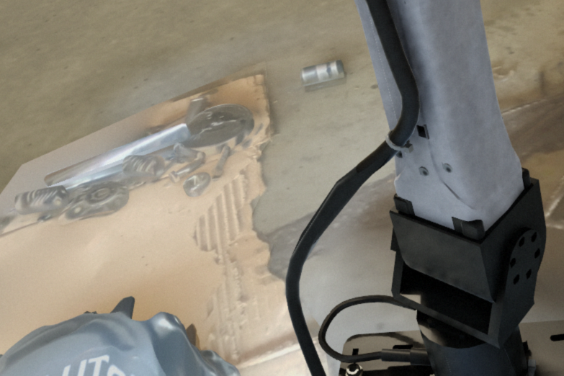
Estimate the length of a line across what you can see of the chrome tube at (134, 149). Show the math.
True size ≈ 17.3 cm
Edges: (44, 183), (190, 129)
Apparent size = sqrt((190 - 44)^2 + (183 - 129)^2) = 156 px
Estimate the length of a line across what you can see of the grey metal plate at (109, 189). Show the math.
True size ≈ 7.3 cm
Edges: (63, 208), (128, 190)
Apparent size = sqrt((128 - 63)^2 + (208 - 190)^2) = 67 px
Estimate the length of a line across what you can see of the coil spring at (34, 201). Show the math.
True size ≈ 5.5 cm
Edges: (15, 205), (67, 195)
Apparent size = sqrt((67 - 15)^2 + (205 - 195)^2) = 53 px
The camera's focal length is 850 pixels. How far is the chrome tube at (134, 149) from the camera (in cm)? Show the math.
Distance = focal length * true size / apparent size = 850 * 17.3 / 156 = 94.3 cm
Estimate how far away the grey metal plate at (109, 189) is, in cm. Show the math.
Distance = focal length * true size / apparent size = 850 * 7.3 / 67 = 92.6 cm
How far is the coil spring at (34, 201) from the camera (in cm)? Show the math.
Distance = focal length * true size / apparent size = 850 * 5.5 / 53 = 88.2 cm
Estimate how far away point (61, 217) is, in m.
0.886
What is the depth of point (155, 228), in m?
0.833
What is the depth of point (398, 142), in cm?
43.9
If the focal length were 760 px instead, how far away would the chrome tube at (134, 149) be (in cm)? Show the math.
Distance = focal length * true size / apparent size = 760 * 17.3 / 156 = 84.3 cm
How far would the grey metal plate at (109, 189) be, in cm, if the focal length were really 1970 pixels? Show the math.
Distance = focal length * true size / apparent size = 1970 * 7.3 / 67 = 214.6 cm
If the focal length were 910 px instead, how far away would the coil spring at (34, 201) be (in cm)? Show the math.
Distance = focal length * true size / apparent size = 910 * 5.5 / 53 = 94.4 cm
